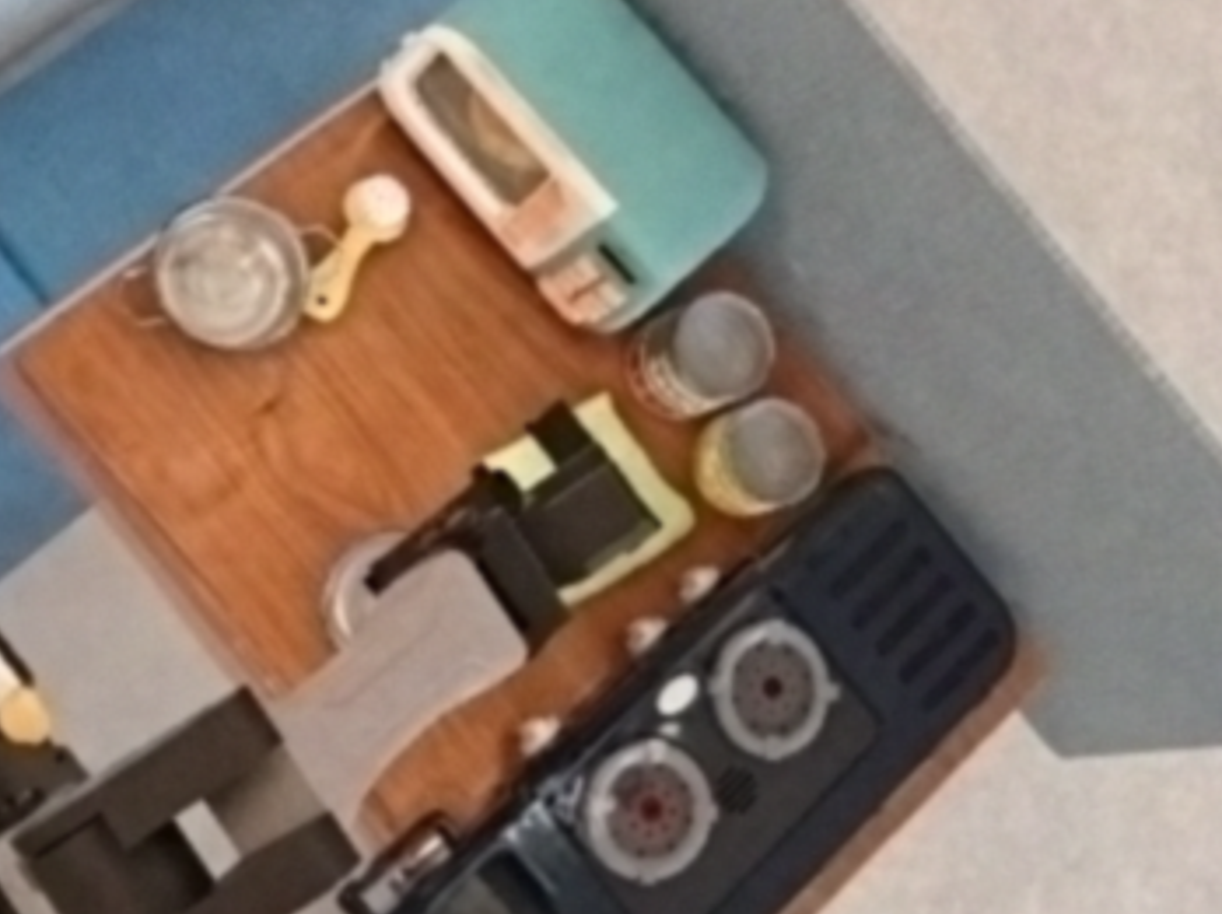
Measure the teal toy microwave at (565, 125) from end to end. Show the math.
True size ≈ 21.1 cm
Endpoints: (458, 3), (690, 269)
Apparent size = √((690 − 458)² + (269 − 3)²) = 353 px
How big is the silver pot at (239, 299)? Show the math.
True size ≈ 9.8 cm
Endpoints: (168, 221), (290, 329)
Apparent size = √((290 − 168)² + (329 − 221)²) = 163 px
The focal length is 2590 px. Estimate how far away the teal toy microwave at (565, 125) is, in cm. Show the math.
Depth = focal length × true size / apparent size = 2590 × 21.1 / 353 = 154.8 cm
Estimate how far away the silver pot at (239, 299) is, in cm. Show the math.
Depth = focal length × true size / apparent size = 2590 × 9.8 / 163 = 155.7 cm
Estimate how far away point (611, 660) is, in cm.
162.1
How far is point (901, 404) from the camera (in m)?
1.683
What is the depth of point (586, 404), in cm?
165.0
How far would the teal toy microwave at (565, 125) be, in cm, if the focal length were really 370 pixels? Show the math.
Depth = focal length × true size / apparent size = 370 × 21.1 / 353 = 22.1 cm
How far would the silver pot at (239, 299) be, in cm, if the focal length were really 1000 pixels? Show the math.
Depth = focal length × true size / apparent size = 1000 × 9.8 / 163 = 60.1 cm
